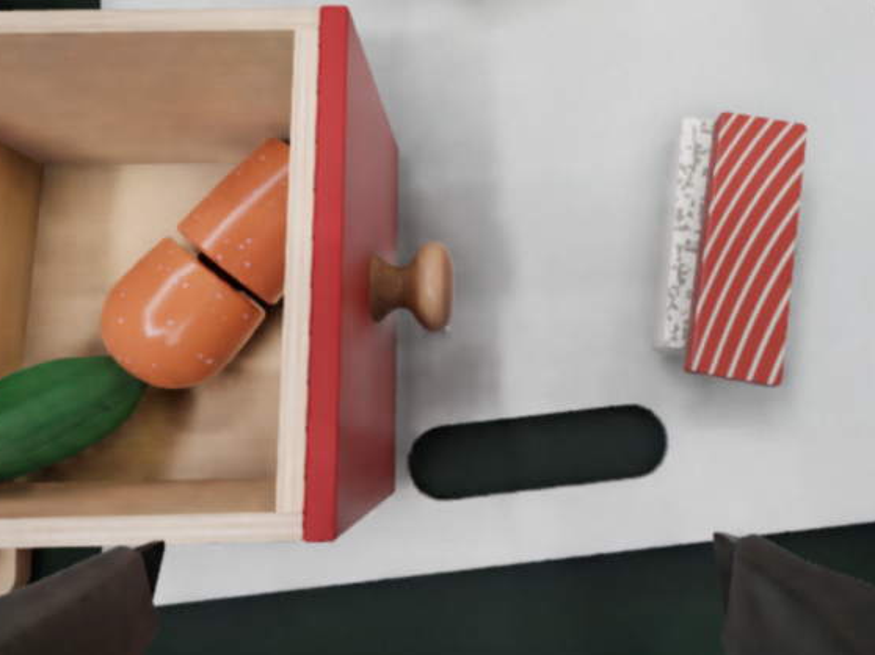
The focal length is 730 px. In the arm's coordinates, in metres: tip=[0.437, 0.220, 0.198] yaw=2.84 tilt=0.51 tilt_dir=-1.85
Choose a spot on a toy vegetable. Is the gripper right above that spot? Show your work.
Toy vegetable: pixel (7, 437)
Spot straight below the gripper: (486, 460)
Error right in the picture ≈ -0.120 m
Error up in the picture ≈ 0.009 m
Picture right, in the arm's axes = (cos(yaw), sin(yaw)) = (cos(2.84), sin(2.84)) = (-0.955, 0.297)
Picture up, in the arm's axes = (-sin(yaw), cos(yaw)) = (-0.297, -0.955)
Move = error right * picture right + error up * picture up = -0.120 * (-0.955, 0.297) + 0.009 * (-0.297, -0.955) = (0.112, -0.044) m
Target = tip + move = (0.437, 0.220) + (0.112, -0.044) = (0.549, 0.176) m
Distance to move = sqrt(0.112^2 + (-0.044)^2) = 0.120 m
Lined up (within 0.02 m)? 0.120 >= 0.02, so no
